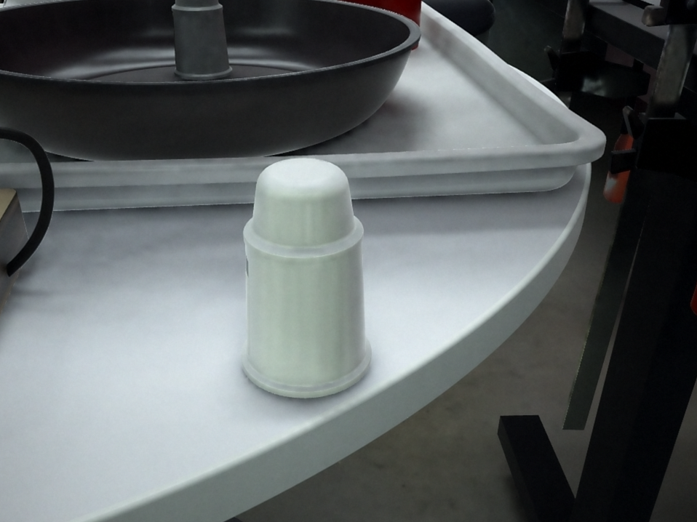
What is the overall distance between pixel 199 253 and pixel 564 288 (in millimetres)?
1510

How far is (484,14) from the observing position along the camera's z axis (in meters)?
2.207

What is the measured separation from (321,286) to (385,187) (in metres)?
0.157

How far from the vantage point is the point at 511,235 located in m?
0.332

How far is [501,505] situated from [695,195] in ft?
2.285

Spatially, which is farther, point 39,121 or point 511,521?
point 511,521

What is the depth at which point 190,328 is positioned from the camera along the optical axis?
0.261 m

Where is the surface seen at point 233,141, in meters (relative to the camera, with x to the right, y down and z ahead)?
(-0.061, -0.064, 0.366)

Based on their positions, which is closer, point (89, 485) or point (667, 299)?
point (89, 485)

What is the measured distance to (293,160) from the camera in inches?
8.53

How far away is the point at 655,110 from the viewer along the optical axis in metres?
0.467

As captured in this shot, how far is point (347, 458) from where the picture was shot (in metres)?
1.189

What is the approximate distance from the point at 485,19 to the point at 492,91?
1.849m

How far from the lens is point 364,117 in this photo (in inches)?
16.71

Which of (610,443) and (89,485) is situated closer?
(89,485)

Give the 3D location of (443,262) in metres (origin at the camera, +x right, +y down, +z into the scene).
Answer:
(0.043, 0.001, 0.307)

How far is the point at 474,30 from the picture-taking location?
2197 mm
